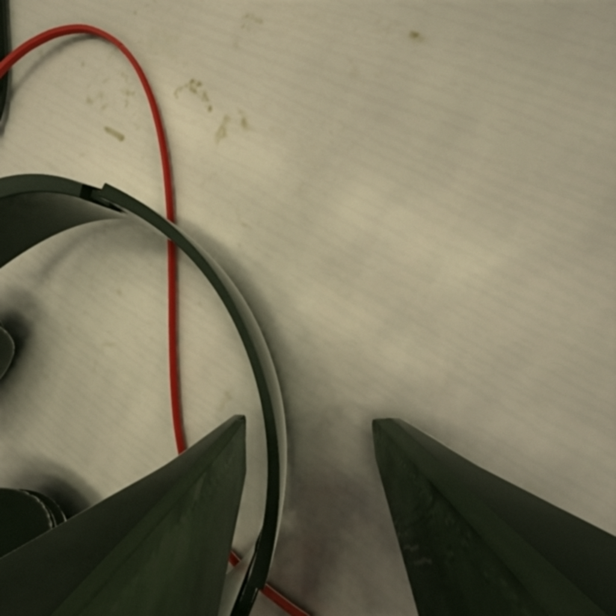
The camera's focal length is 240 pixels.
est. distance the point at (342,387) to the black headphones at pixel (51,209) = 120 millimetres.
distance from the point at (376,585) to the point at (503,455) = 64 millimetres.
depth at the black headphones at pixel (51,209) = 83 millimetres.
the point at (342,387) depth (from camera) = 86 millimetres.
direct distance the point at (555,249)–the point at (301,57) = 110 millimetres.
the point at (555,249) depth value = 73 millimetres.
